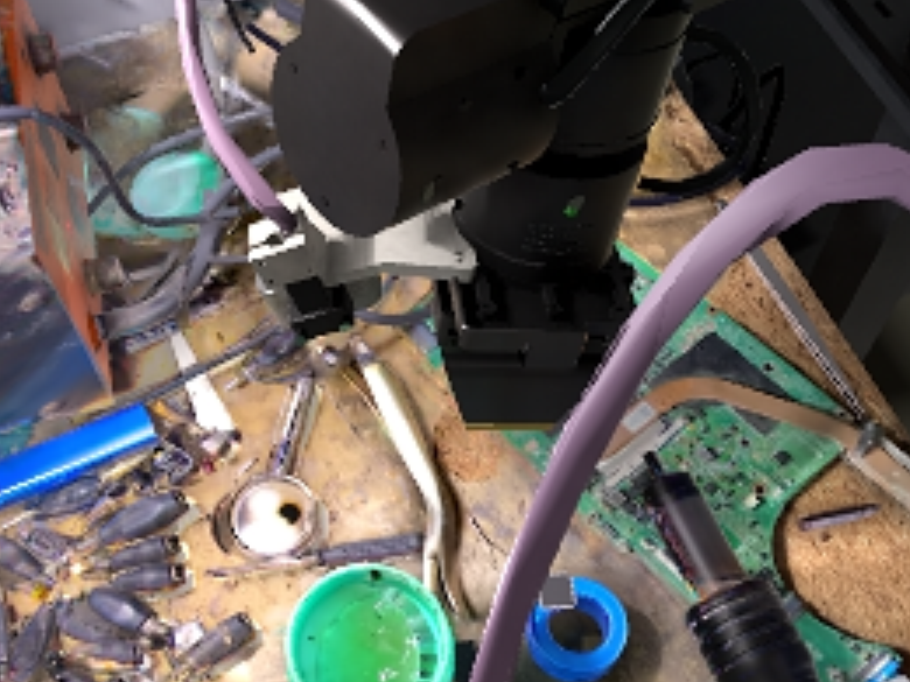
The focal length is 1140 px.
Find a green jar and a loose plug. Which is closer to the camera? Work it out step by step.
Green jar: pixel (376, 666), depth ≈ 43.7 cm
Loose plug: pixel (43, 634), depth ≈ 50.0 cm
Compare the depths: 43.7 < 50.0
Answer: green jar
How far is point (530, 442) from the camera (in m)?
0.53
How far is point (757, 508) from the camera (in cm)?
50.5
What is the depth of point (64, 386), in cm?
54.0
